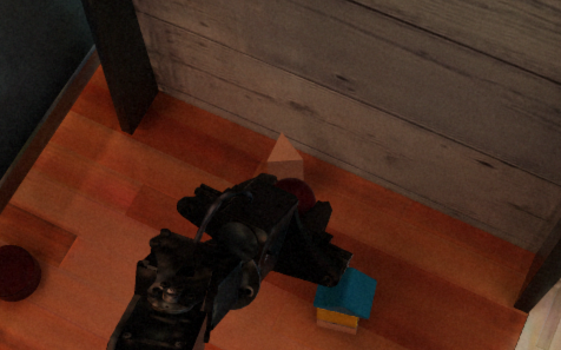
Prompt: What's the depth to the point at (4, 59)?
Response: 76.7 cm

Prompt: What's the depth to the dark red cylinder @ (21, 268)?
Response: 68.3 cm

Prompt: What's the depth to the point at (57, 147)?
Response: 74.1 cm

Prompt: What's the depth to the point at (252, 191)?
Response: 49.5 cm

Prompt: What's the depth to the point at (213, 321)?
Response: 45.2 cm

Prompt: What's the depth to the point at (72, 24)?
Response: 83.1 cm

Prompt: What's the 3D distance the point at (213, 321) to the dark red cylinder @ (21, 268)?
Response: 28.0 cm

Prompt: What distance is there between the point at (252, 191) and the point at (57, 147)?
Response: 29.7 cm

